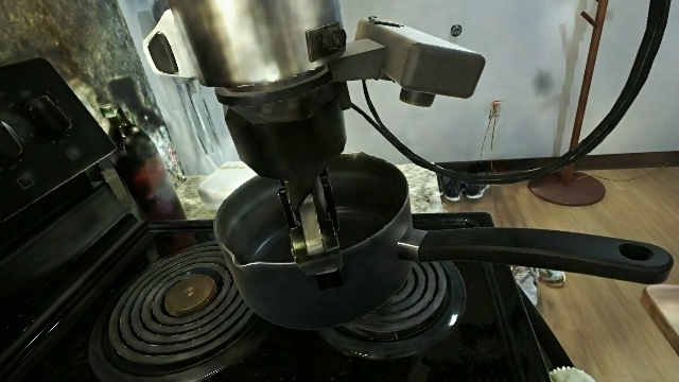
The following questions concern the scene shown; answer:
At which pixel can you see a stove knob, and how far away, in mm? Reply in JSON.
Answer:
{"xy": [42, 106], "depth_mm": 450}

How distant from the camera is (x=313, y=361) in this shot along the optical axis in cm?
36.5

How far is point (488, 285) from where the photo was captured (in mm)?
416

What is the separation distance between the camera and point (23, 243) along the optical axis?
466 mm

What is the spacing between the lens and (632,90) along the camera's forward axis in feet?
0.654

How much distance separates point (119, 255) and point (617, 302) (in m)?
1.700

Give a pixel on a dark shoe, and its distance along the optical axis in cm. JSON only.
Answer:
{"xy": [449, 194], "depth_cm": 216.8}

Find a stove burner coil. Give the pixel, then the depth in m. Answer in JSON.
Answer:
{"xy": [186, 294], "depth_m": 0.456}

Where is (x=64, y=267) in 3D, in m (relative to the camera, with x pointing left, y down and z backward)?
(0.390, 0.109, -0.512)

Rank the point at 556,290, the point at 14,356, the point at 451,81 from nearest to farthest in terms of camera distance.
1. the point at 451,81
2. the point at 14,356
3. the point at 556,290

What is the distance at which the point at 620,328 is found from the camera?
132.3cm

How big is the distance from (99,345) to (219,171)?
43.8 cm

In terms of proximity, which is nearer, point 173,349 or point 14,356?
point 173,349

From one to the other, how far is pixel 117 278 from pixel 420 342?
1.419 feet

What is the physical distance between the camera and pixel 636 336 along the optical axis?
4.222 feet

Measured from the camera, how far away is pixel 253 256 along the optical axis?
17.63 inches

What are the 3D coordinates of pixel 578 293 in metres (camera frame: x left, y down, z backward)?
(-0.977, 0.418, -1.478)

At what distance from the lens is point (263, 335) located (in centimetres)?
39.9

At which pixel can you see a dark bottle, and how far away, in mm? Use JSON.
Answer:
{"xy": [154, 178], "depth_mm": 638}

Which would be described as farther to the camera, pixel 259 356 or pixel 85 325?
pixel 85 325

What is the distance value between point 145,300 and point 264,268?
0.245m
